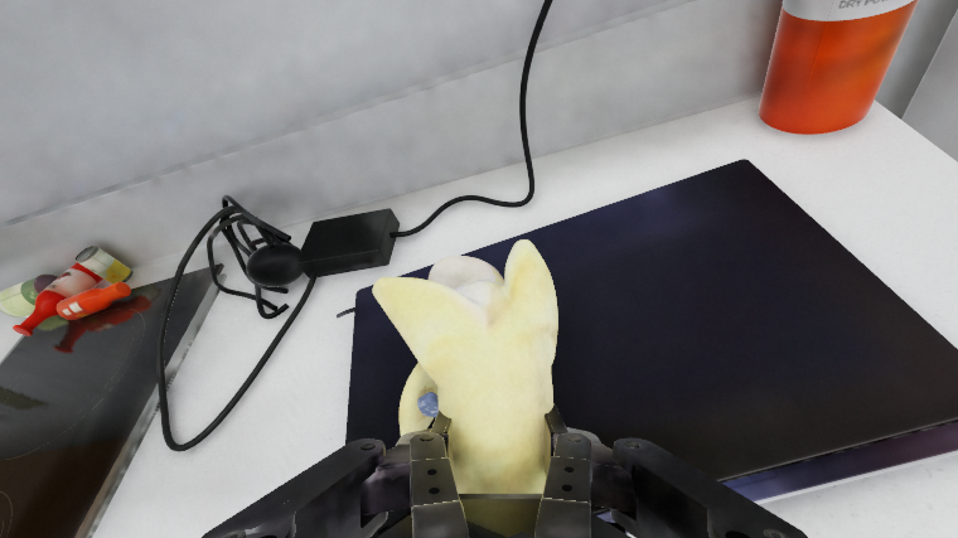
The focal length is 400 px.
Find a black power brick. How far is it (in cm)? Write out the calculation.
Pixel: (346, 242)
Opposite edges: (302, 252), (389, 236)
Apparent size = √((389 - 302)² + (252 - 236)²) = 88 px
Physical size ≈ 9.3 cm
Distance = focal length × physical size / apparent size = 400 × 9.3 / 88 = 42.3 cm
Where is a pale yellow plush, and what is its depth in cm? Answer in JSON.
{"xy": [498, 371], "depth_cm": 15.9}
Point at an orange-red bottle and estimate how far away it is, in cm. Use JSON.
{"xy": [121, 290], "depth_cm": 48.8}
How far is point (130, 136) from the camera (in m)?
0.432
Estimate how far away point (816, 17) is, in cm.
29.1
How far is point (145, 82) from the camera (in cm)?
39.0
